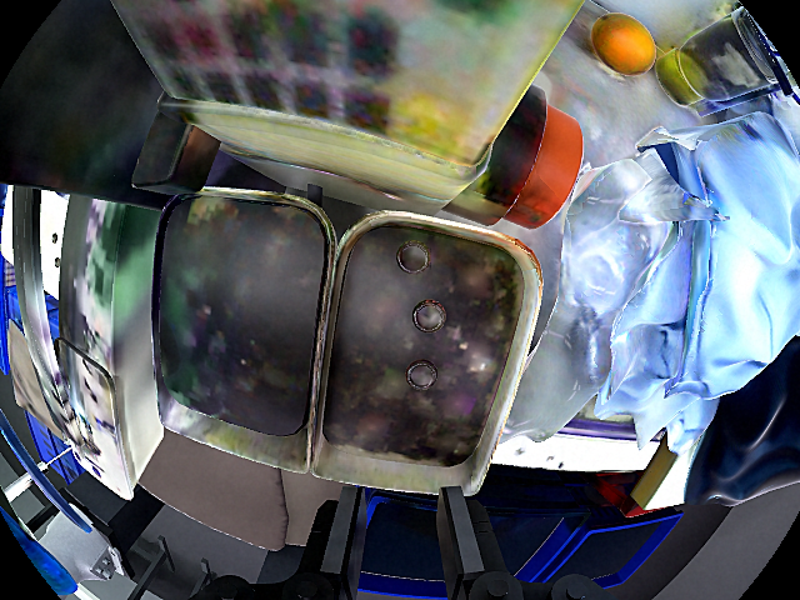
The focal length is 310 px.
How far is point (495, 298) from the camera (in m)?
0.129
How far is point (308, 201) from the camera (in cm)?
11.1
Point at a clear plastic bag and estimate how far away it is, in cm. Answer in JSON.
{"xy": [604, 260], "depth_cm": 18.1}
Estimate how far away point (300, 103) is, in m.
0.062
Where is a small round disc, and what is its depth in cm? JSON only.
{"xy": [423, 380], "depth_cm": 13.1}
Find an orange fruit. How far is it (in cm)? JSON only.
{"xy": [619, 43], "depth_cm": 15.8}
